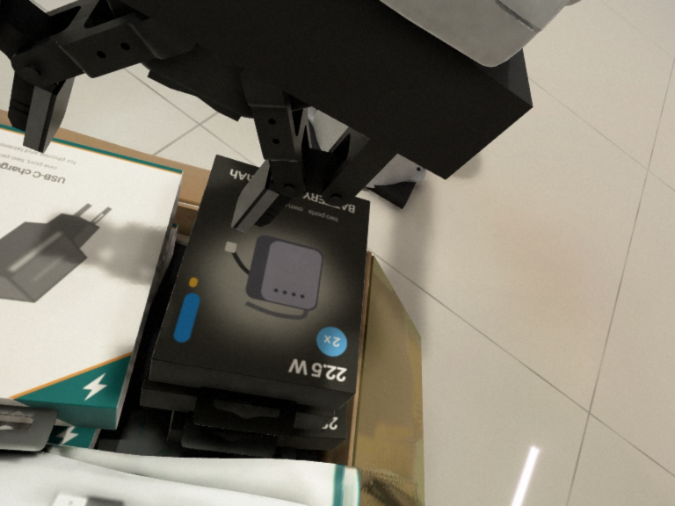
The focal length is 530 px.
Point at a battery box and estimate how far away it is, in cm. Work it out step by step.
Pixel: (253, 320)
Opposite edges: (176, 280), (360, 336)
Span in the image = sqrt((360 - 176)^2 + (336 - 280)^2) = 192 px
Real span: about 9.8 cm
Distance = focal length * real span / span in the image = 530 * 9.8 / 192 = 27.1 cm
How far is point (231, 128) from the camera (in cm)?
65.9
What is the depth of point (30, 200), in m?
0.278
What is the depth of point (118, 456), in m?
0.251
